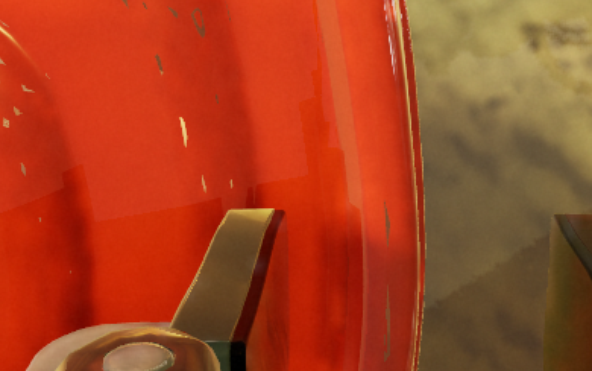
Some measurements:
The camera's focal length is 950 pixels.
What depth does the camera see point (565, 216) at? A rough figure will do. Tell me briefly.
Answer:
Its depth is about 11 cm.
Work out whether point (59, 361) or point (563, 359) is the more distant one. Tell me briefly.
Answer:
Point (563, 359) is the more distant one.
Can you tell how far point (548, 336) is from the camera? A rough figure will do. Tell me briefly.
Answer:
It's 11 cm away.
How far into the scene is point (556, 365), counting from the camera? A rough figure will do. Tell me briefly.
Answer:
Roughly 11 cm.
distance camera point (562, 304)
A rough figure will do. Tell me briefly.
Answer:
10 cm.
